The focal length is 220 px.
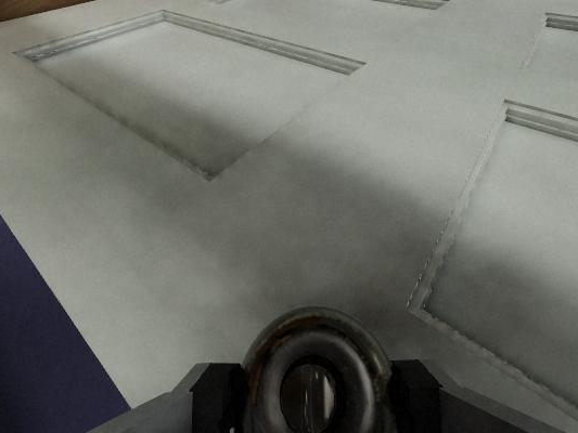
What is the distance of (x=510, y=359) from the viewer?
11.9cm

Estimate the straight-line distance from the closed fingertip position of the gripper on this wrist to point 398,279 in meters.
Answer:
0.085

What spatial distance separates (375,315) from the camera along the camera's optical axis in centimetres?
12.6

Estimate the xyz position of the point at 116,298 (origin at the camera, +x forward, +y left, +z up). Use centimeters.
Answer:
(15.1, 10.5, -5.1)

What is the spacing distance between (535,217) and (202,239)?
0.267 m

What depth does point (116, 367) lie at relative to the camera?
12.9 centimetres

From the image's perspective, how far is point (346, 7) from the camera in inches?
20.80

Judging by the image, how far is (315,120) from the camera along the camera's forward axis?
0.242 meters

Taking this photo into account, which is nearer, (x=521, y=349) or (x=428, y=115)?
(x=521, y=349)

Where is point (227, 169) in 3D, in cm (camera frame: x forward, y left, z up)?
(21.0, 5.4, 4.3)

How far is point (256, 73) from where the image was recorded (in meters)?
0.357

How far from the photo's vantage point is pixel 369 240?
0.154 metres

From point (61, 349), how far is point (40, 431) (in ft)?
0.303

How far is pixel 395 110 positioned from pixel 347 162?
103 millimetres

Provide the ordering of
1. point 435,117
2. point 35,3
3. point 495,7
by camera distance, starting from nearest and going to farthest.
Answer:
point 435,117, point 495,7, point 35,3

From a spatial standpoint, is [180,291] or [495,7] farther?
[495,7]

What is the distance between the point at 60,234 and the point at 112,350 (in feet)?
0.353

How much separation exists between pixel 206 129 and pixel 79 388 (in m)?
0.384

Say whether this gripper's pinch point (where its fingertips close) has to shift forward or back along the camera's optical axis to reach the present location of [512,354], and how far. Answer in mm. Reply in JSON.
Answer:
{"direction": "forward", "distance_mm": 40}

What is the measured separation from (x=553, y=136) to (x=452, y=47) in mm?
208

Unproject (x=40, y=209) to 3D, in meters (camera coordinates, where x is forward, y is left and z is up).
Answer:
(0.202, 0.198, 0.006)

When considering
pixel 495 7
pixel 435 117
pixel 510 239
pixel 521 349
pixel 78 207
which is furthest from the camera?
pixel 495 7

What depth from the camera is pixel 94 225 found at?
18.7cm

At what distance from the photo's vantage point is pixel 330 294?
13.6cm

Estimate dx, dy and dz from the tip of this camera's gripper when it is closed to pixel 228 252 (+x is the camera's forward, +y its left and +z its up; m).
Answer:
(0.081, 0.050, 0.034)

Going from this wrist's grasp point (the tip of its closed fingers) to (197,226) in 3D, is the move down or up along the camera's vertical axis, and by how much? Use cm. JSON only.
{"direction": "up", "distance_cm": 5.1}

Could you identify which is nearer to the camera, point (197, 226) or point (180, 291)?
point (180, 291)
